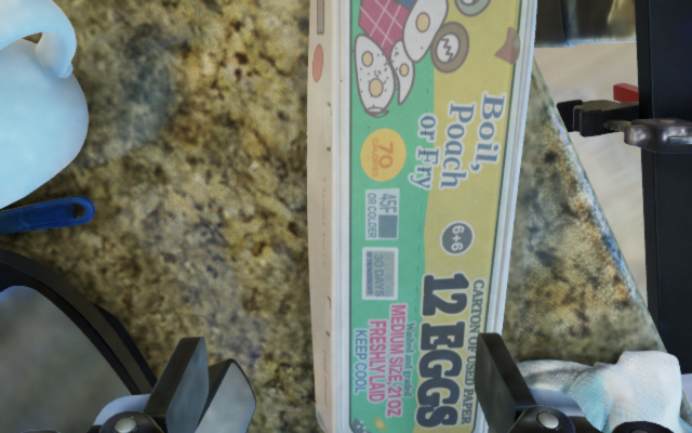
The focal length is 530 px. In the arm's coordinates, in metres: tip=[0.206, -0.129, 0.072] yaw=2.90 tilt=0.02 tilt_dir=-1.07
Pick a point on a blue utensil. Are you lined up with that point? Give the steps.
Blue utensil: at (61, 212)
Where the gripper would land: (345, 251)
Error right in the image ≈ -0.171 m
Error up in the image ≈ 0.000 m
Image right, in the arm's axes = (cos(yaw), sin(yaw)) = (cos(2.90), sin(2.90)) = (-0.971, 0.239)
Image up, in the arm's axes = (-sin(yaw), cos(yaw)) = (-0.239, -0.971)
Move = error right × image right + error up × image up = -0.171 × (-0.971, 0.239) + 0.000 × (-0.239, -0.971) = (0.166, -0.041) m
Goal = tip + move = (0.206, -0.129) + (0.166, -0.041) = (0.372, -0.170) m
Length of the move = √(0.166² + (-0.041)²) = 0.171 m
Lined up (within 0.02 m)? 0.171 ≥ 0.02, so no
